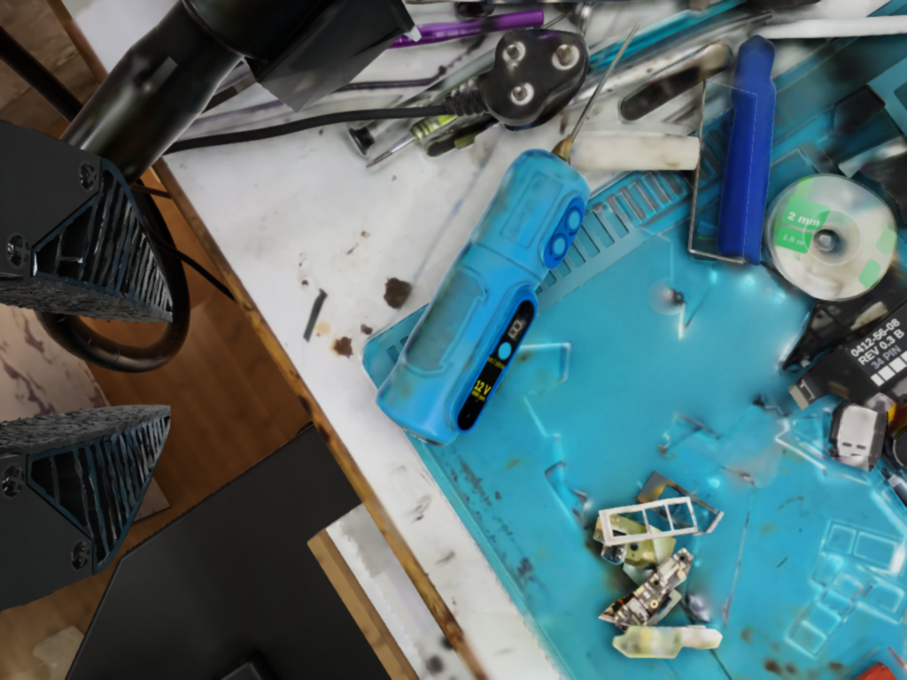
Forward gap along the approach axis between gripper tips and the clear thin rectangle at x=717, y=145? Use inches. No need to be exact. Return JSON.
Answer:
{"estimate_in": 6}
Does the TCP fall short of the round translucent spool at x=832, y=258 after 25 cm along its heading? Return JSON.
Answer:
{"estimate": false}
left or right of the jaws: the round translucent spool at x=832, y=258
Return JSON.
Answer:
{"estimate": "right"}
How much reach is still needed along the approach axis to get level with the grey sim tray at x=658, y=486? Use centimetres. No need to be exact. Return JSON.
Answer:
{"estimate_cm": 16}
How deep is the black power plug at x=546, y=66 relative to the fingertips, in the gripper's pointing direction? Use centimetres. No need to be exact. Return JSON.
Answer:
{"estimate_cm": 14}
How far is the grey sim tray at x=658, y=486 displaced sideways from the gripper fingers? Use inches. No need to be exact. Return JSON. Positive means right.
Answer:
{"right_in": 6}
